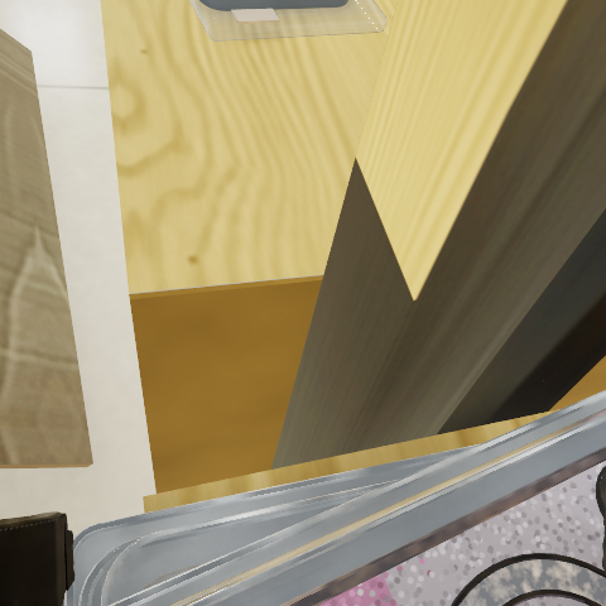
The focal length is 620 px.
Relative to the claw's center line in the wrist camera, how far up or down is pixel (x=206, y=559)? (Unit: centimeters)
Answer: Offset is 1.9 cm down.
Project the fingertip-to-pixel (x=264, y=518) vector onto the approach axis: how long is it? (Unit: centimeters)
Answer: Looks like 3.5 cm.
how far is pixel (x=42, y=461) away from the gripper tips
(Unit: centimeters)
Answer: That's about 24.7 cm.
How should I move, left or right, to get my gripper in line with pixel (x=206, y=559)?
Answer: Left for pixel (x=206, y=559).
